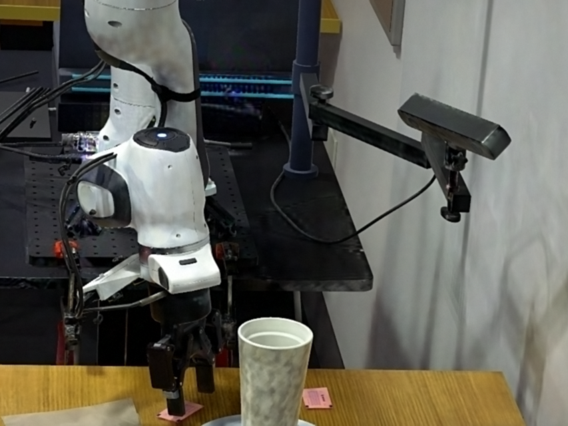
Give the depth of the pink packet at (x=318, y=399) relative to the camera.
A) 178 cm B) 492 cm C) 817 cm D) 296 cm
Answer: D
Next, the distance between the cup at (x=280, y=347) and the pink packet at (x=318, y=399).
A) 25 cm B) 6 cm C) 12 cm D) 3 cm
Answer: A
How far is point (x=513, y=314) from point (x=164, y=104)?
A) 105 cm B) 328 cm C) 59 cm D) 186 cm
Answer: C
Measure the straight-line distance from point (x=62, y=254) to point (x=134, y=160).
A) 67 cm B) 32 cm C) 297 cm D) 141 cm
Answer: B
